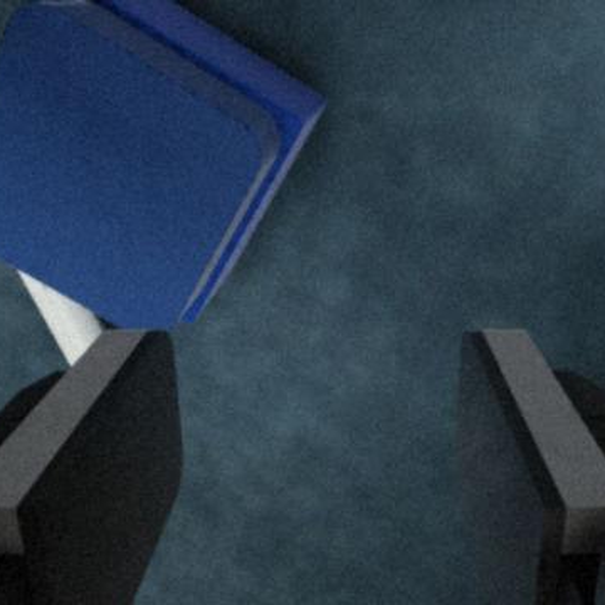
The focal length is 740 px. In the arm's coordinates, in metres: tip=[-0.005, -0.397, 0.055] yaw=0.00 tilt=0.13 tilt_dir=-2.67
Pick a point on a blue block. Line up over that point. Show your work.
Blue block: at (150, 116)
Where the gripper would land: (394, 156)
Error right in the image: about -0.049 m
Error up in the image: about 0.020 m
Image right, in the arm's axes = (cos(yaw), sin(yaw)) = (cos(0.00), sin(0.00)) = (1.000, 0.000)
Image up, in the arm's axes = (-sin(yaw), cos(yaw)) = (0.000, 1.000)
Move = error right * image right + error up * image up = -0.049 * (1.000, 0.000) + 0.020 * (0.000, 1.000) = (-0.049, 0.020) m
Target = tip + move = (-0.005, -0.397) + (-0.049, 0.020) = (-0.054, -0.377) m
Distance to move = sqrt((-0.049)^2 + 0.020^2) = 0.053 m
Lined up to begin with (within 0.02 m)? 0.053 >= 0.02, so no
